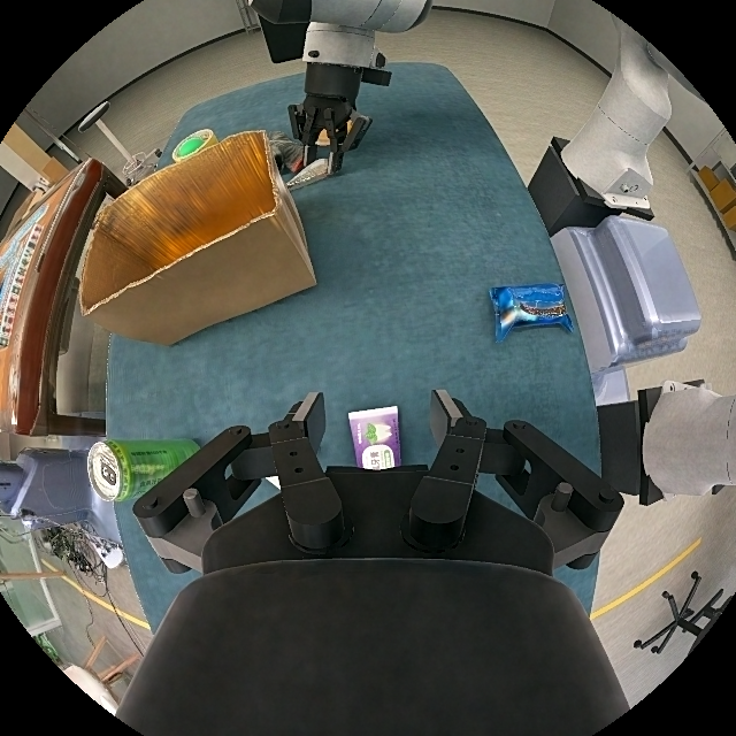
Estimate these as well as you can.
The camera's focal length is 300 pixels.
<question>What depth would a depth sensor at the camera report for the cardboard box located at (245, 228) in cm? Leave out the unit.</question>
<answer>19.8</answer>
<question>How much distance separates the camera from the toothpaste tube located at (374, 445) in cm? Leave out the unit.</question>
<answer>29.4</answer>
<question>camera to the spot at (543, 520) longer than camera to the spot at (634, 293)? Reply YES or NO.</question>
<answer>NO</answer>
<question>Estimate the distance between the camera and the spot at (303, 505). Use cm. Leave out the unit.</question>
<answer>5.8</answer>
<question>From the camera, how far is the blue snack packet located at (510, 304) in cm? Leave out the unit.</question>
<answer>29.7</answer>
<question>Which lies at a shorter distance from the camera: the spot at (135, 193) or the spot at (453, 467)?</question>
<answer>spot at (453, 467)</answer>
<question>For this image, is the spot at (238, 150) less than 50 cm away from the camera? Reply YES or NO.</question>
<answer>YES</answer>
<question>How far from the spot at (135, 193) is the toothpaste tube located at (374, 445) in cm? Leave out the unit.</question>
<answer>38.6</answer>
